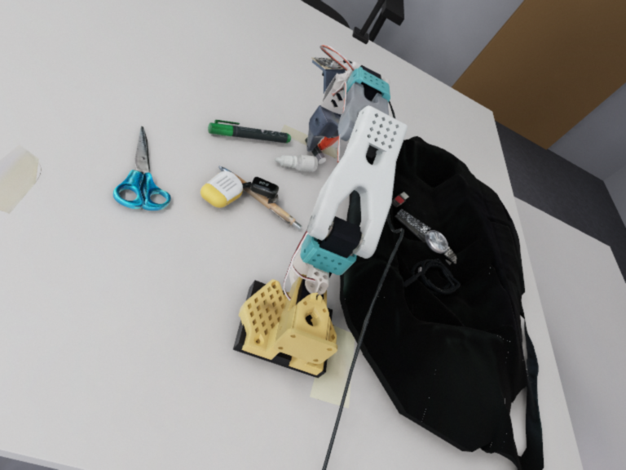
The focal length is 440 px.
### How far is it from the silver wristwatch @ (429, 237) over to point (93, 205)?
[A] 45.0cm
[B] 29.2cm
[A] 45.0cm

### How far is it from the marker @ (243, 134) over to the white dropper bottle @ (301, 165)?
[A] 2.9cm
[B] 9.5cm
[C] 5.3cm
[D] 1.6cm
[B] 9.5cm

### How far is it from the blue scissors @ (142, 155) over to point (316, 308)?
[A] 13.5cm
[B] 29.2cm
[B] 29.2cm

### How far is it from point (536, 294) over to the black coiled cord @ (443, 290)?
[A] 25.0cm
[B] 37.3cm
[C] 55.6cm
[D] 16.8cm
[A] 25.0cm

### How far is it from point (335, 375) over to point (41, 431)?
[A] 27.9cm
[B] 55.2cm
[A] 27.9cm

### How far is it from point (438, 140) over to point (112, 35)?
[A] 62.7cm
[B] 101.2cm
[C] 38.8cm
[A] 62.7cm

